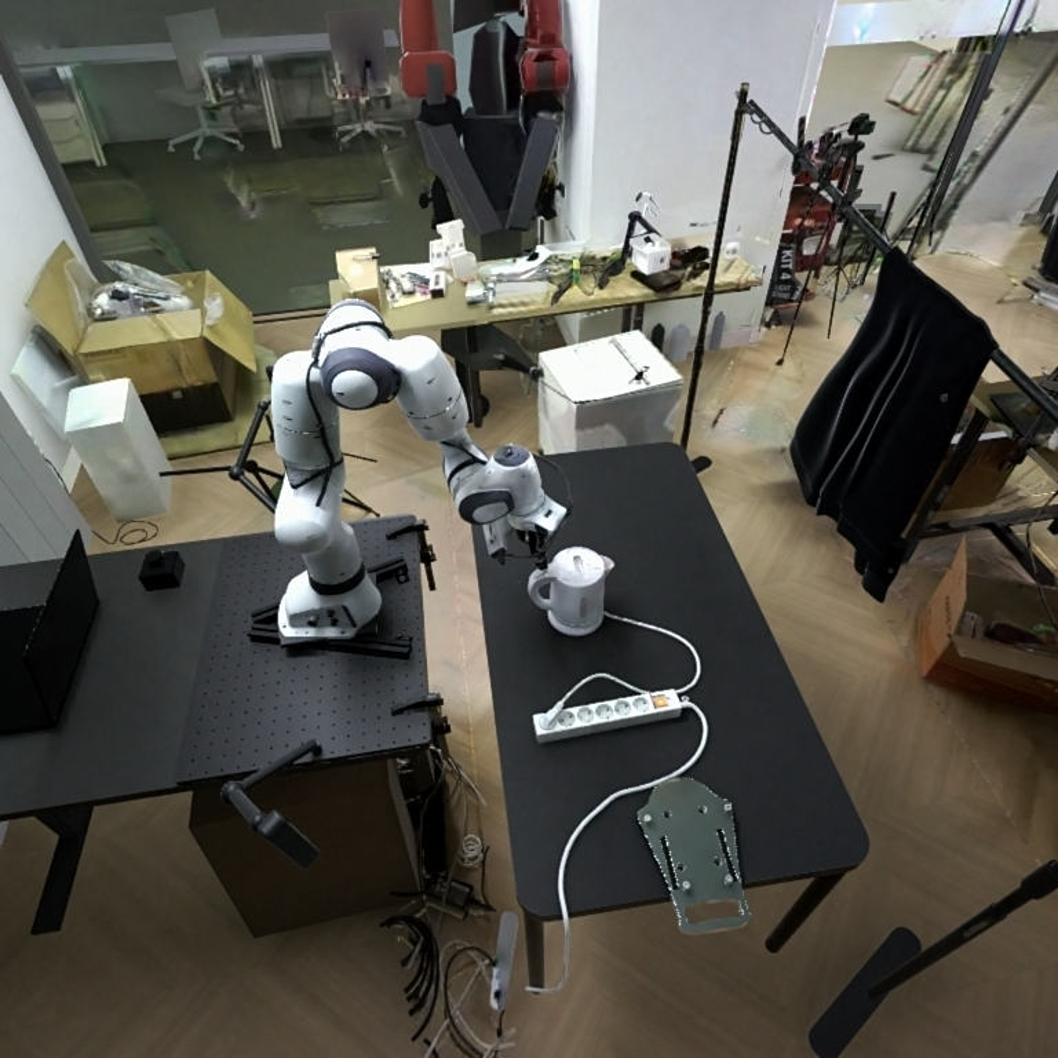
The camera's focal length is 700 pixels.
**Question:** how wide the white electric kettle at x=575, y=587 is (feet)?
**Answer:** 0.6 feet

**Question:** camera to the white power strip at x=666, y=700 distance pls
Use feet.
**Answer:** 5.1 feet

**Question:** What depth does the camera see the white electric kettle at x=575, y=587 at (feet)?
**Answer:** 5.2 feet

